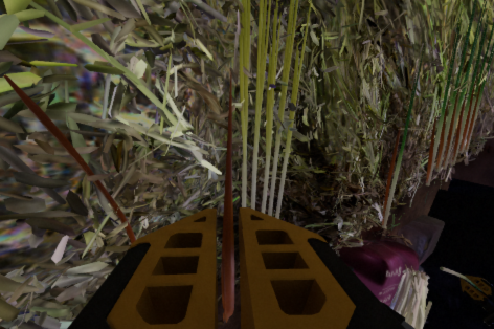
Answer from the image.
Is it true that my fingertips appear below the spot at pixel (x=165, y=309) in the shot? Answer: No.
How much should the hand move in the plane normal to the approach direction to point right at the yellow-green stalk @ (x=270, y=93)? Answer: Right: 2.8 in, down: 0.6 in.
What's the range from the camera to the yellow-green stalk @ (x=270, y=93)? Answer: 12.8 in.
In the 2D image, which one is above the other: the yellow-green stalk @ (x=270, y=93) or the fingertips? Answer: The yellow-green stalk @ (x=270, y=93).
